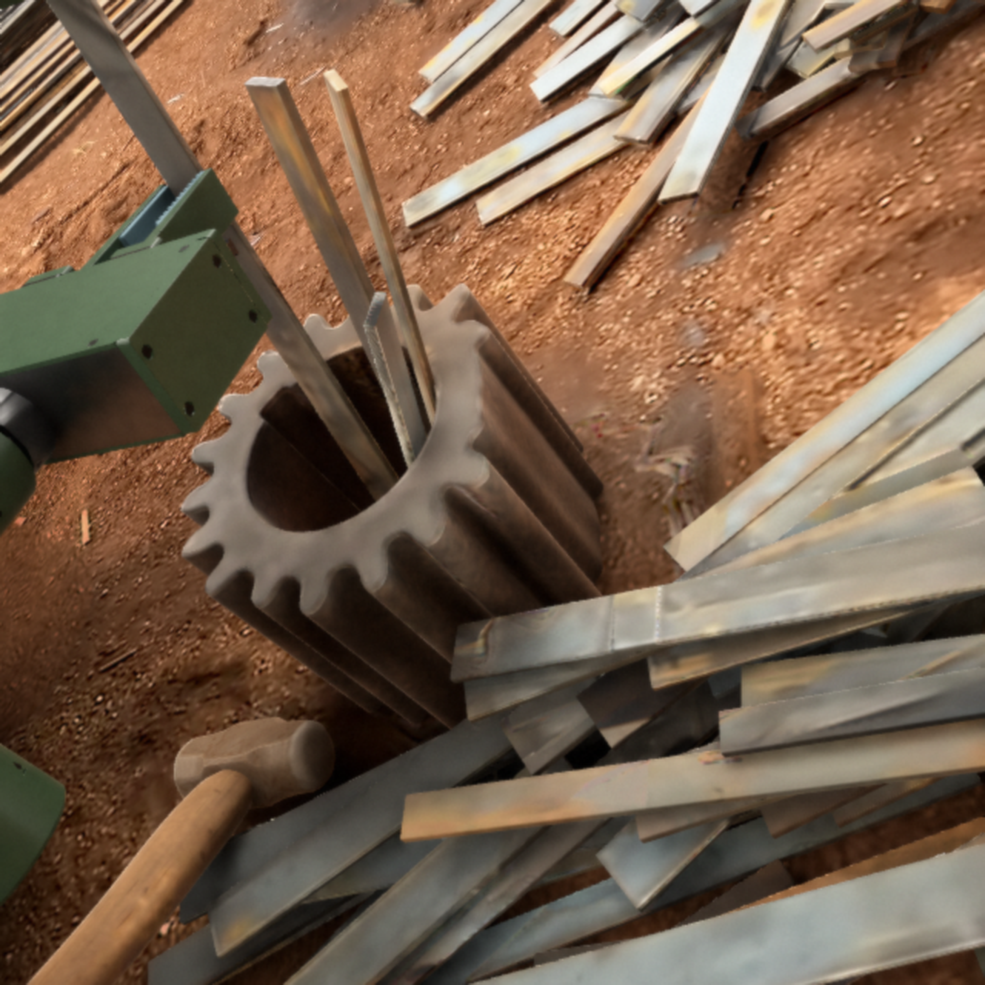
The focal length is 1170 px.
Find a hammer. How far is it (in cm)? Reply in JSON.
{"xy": [105, 941], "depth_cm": 52.1}
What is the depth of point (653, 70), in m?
0.86
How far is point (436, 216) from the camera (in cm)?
90.7
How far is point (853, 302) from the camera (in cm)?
65.2
